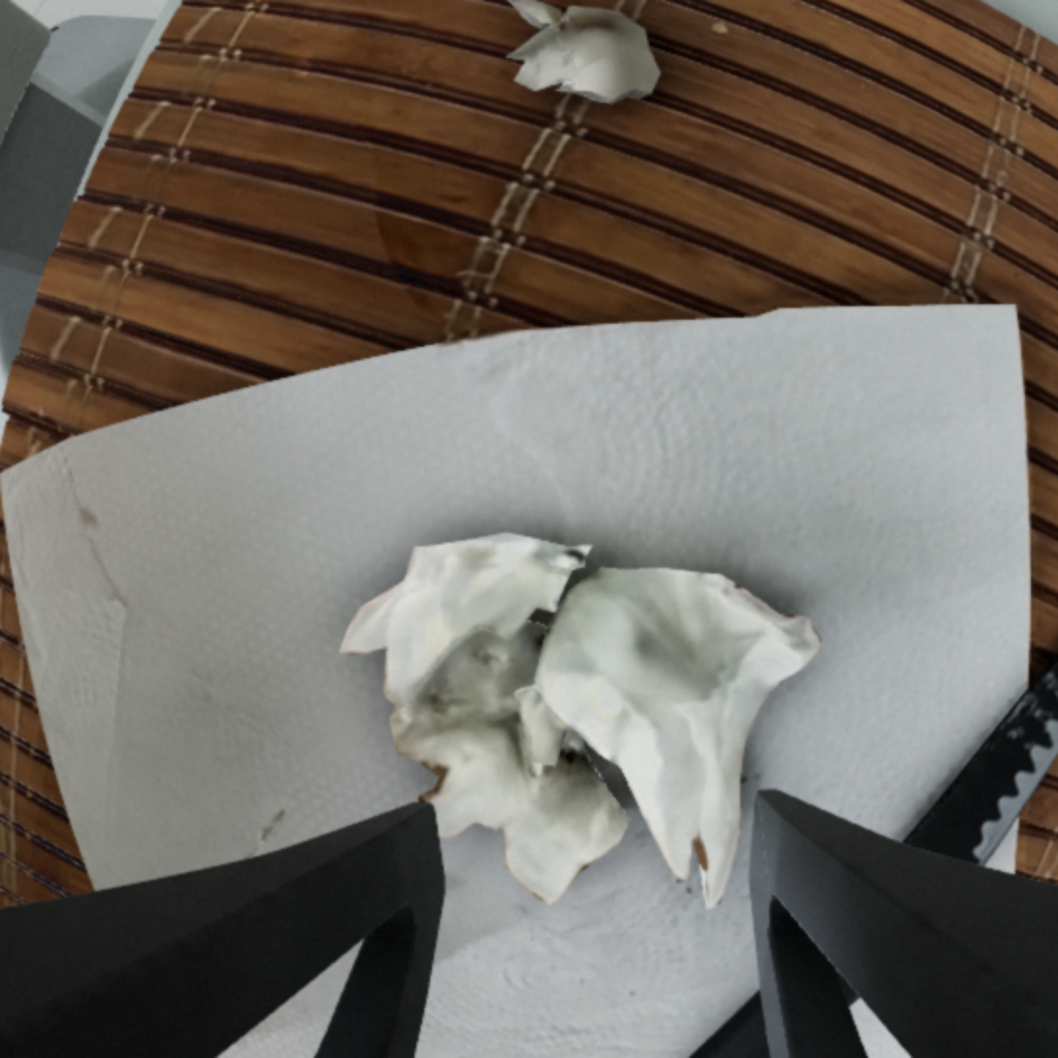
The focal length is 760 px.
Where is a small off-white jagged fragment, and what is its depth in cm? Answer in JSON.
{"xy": [601, 39], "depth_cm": 10.9}
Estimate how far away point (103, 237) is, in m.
0.118
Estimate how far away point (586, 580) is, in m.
0.126
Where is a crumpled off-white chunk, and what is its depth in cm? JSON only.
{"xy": [679, 684], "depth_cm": 12.2}
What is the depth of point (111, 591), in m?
0.127
